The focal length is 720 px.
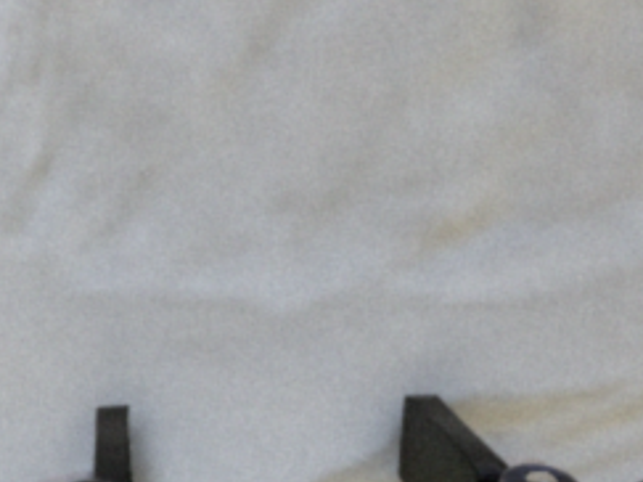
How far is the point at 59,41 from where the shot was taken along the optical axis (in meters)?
0.14

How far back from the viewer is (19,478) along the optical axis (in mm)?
151

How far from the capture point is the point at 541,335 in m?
0.18

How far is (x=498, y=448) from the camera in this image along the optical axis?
18.7 centimetres

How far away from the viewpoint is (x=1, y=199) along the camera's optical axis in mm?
139

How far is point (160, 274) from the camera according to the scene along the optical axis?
0.15 meters

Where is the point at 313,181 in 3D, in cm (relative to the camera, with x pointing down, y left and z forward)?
(-1.2, 0.4, 16.1)

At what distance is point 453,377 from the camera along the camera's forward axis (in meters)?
0.17

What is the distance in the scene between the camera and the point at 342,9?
158 mm

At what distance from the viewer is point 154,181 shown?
152 millimetres

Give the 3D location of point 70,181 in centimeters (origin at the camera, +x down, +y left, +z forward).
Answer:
(-1.2, 5.4, 14.6)

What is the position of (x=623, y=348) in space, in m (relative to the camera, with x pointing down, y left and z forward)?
(0.027, -0.066, 0.185)
